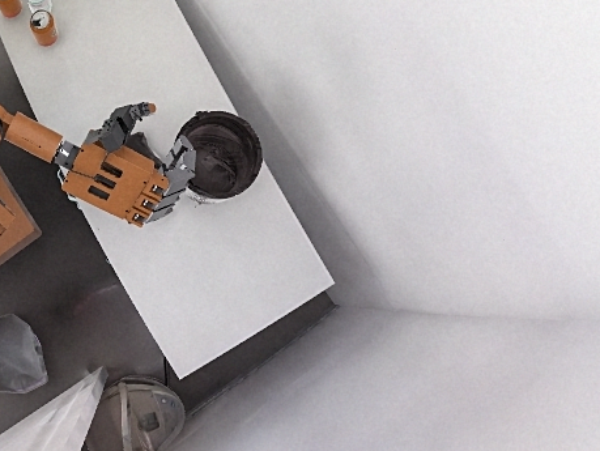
1. If I'm looking through this camera, how far away is the spot at (130, 165)?
[A] 0.5 metres [B] 3.1 metres [C] 0.9 metres [D] 1.7 metres
C
2. The spot at (34, 140) closer than the spot at (136, 384)?
[A] No [B] Yes
B
3. Determine whether the spot at (133, 394) is located at a distance greater than 3 metres from the camera.
[A] Yes [B] No
B
4. Need depth of the spot at (5, 362) from the camera.
[A] 3.6 metres [B] 6.8 metres [C] 1.9 metres [D] 1.0 metres
C
